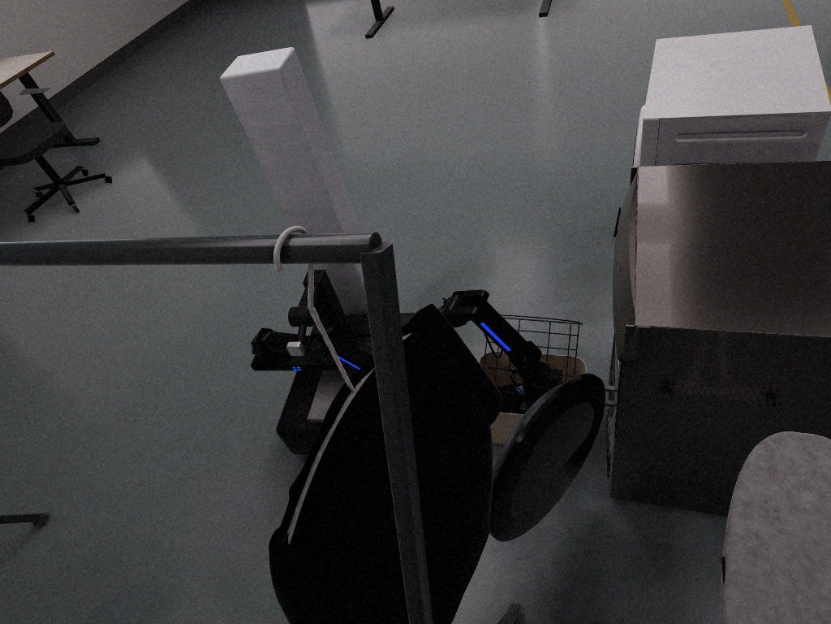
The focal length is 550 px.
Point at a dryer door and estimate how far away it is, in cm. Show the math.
Location: (529, 462)
Edges: (493, 537), (591, 373)
Apparent span = √((591 - 493)² + (537 - 373)²) = 191 px
True span ≈ 45.9 cm
Depth = focal length × true span / apparent span = 550 × 45.9 / 191 = 132.2 cm
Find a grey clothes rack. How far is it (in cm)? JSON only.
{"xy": [387, 338], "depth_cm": 52.9}
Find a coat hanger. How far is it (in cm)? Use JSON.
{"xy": [311, 287], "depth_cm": 57.3}
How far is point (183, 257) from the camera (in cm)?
56.6
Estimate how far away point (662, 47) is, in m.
2.03
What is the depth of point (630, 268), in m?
1.26
